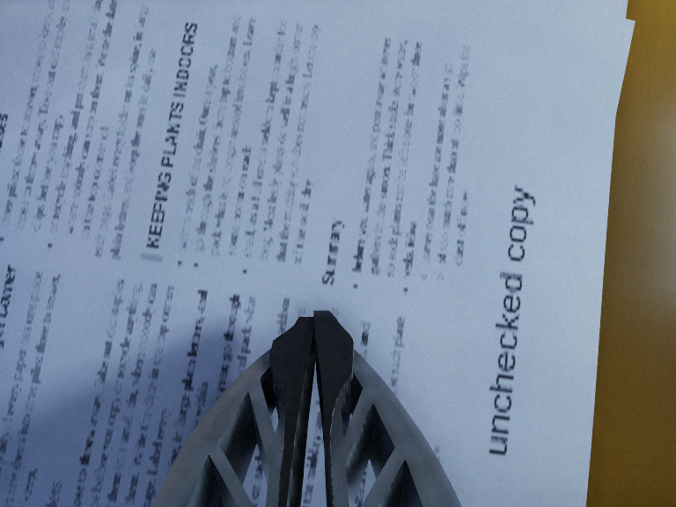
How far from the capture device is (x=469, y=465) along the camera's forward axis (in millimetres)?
143

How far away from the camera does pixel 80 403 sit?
145 mm

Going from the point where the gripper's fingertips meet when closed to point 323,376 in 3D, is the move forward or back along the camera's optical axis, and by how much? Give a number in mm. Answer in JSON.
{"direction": "back", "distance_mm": 23}

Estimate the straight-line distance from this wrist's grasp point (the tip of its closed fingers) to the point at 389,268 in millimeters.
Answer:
33

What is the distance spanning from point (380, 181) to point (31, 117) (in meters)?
0.099

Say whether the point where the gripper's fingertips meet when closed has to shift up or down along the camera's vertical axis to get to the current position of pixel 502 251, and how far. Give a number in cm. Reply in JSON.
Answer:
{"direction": "up", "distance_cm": 2.1}

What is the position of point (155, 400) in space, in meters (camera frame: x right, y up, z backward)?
(-0.048, -0.038, -0.145)

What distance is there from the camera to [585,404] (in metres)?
0.145

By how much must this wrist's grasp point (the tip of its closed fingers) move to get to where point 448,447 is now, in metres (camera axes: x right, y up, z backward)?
(0.034, -0.029, -0.015)

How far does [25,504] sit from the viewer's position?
0.142 meters

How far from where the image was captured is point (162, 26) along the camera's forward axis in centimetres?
15.8

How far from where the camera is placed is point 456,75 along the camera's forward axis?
156mm

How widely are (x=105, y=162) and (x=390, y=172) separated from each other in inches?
3.10

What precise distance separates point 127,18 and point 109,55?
12 millimetres

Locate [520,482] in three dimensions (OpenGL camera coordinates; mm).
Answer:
(47, -59, -143)

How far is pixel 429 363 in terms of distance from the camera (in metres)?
0.147

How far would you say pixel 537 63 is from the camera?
15.7 centimetres

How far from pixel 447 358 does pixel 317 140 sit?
6.9 centimetres

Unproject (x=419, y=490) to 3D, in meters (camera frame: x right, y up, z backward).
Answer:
(0.012, -0.036, -0.085)

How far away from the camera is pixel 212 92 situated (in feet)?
0.511

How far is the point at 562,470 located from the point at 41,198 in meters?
0.156

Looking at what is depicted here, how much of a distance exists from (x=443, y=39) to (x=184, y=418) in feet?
0.413
